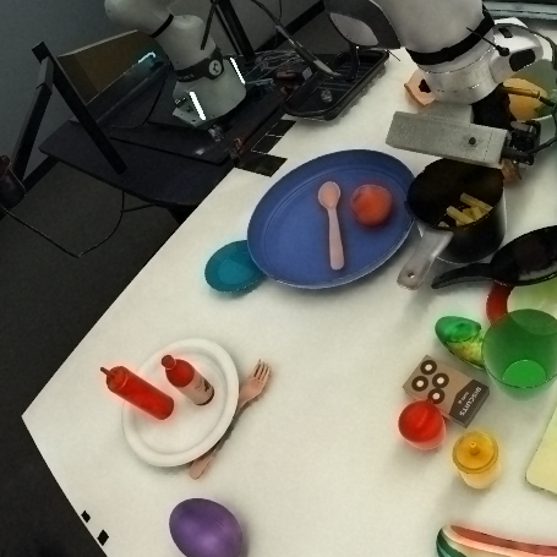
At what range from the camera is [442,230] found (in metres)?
0.459

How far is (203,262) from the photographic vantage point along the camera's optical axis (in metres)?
0.715

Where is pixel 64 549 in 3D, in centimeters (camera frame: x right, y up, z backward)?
(-78.0, -100.9, -134.8)

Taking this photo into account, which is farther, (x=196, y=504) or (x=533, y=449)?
(x=196, y=504)

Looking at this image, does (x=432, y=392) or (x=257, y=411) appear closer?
(x=432, y=392)

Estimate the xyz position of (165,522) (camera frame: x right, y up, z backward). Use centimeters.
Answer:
(-13.5, -28.8, -47.6)

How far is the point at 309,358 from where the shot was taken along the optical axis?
53.4 cm

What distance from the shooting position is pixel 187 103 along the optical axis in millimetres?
1027

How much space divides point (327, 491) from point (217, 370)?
21.3cm

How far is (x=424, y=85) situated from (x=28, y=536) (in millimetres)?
1961

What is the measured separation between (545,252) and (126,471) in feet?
1.859

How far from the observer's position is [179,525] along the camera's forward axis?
0.399 metres

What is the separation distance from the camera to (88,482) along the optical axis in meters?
0.548

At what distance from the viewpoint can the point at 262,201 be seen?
688 millimetres

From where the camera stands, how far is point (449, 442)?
405mm

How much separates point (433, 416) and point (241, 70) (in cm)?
115.2

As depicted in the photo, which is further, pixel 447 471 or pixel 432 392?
pixel 432 392
